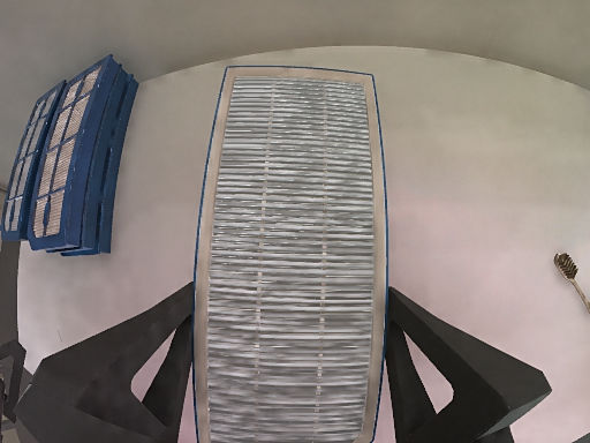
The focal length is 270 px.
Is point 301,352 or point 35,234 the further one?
point 35,234

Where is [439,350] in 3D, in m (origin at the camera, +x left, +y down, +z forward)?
(-0.041, 0.037, 0.062)

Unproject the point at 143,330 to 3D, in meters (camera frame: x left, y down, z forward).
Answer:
(0.043, 0.031, 0.063)

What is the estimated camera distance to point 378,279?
0.343 feet

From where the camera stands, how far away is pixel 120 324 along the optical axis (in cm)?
6.4

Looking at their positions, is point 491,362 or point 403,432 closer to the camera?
point 491,362

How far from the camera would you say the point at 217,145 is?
0.11 m

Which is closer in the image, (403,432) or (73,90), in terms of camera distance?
(403,432)

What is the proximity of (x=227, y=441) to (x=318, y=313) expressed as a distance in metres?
0.07

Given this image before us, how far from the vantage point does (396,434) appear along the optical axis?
7.5 centimetres

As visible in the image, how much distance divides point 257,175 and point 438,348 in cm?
9.6

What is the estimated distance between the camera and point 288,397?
0.308ft

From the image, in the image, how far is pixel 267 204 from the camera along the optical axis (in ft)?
0.36

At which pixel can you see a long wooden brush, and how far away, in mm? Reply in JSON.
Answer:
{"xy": [567, 263], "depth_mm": 127}

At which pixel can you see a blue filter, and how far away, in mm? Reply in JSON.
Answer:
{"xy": [68, 140], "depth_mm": 179}

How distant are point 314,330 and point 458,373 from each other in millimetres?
60

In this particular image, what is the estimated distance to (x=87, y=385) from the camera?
1.43 inches

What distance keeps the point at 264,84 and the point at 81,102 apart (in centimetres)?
22.4

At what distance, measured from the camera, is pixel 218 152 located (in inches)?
4.47
